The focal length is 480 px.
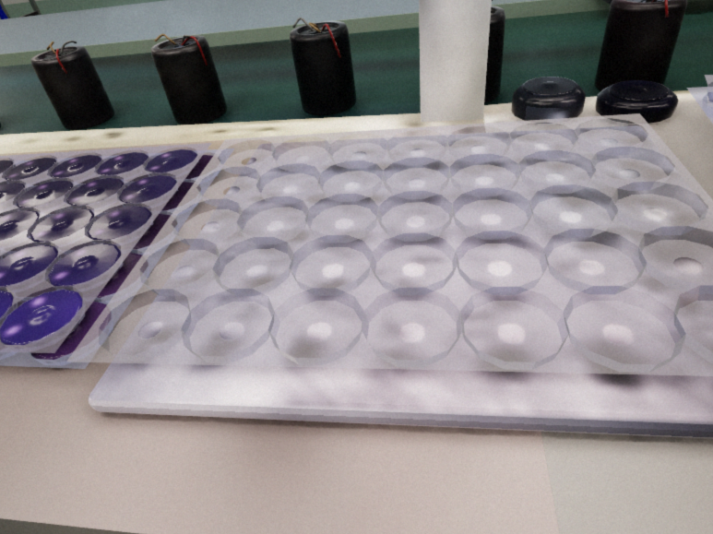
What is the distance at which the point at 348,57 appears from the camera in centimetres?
51.0

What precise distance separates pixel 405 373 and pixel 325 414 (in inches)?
1.55

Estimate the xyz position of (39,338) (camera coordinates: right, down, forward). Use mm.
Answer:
(-169, 38, 253)

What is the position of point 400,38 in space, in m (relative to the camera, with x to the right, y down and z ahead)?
(0.069, -0.355, 0.737)

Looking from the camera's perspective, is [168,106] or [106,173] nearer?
[106,173]

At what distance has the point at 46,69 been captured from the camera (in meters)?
0.542

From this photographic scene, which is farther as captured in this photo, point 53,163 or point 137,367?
point 53,163

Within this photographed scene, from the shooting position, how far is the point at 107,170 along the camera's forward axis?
0.406 metres

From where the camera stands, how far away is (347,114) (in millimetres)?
530

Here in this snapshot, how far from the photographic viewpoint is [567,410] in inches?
7.50

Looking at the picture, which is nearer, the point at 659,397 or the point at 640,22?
the point at 659,397

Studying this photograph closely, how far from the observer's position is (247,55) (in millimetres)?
763

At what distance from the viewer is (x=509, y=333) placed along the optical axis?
8.80 inches

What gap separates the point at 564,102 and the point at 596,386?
0.281 m

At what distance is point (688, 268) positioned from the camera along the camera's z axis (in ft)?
0.795

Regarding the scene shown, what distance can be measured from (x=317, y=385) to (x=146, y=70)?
0.742 m

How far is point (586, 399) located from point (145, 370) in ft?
0.648
